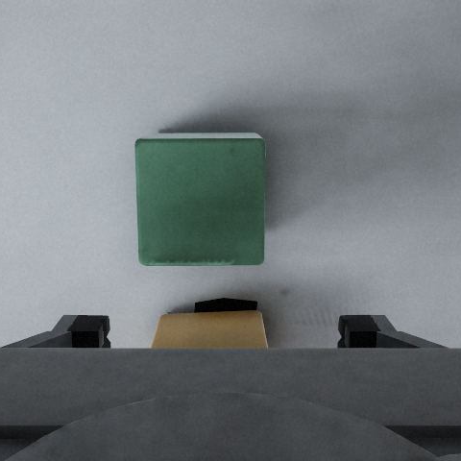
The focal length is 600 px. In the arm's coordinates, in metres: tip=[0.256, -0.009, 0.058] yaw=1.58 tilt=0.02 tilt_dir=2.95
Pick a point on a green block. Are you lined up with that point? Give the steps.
Green block: at (216, 175)
Where the gripper would land: (223, 274)
Gap right in the image ≈ -0.003 m
Gap up in the image ≈ 0.051 m
Image right, in the arm's axes = (cos(yaw), sin(yaw)) = (cos(1.58), sin(1.58)) = (-0.009, 1.000)
Image up, in the arm's axes = (-sin(yaw), cos(yaw)) = (-1.000, -0.009)
Move = gap right × image right + gap up × image up = -0.003 × (-0.009, 1.000) + 0.051 × (-1.000, -0.009) = (-0.051, -0.003) m
Target = tip + move = (0.256, -0.009) + (-0.051, -0.003) = (0.205, -0.012) m
Distance to move = √((-0.051)² + (-0.003)²) = 0.051 m
Lined up (within 0.02 m)? 0.051 ≥ 0.02, so no
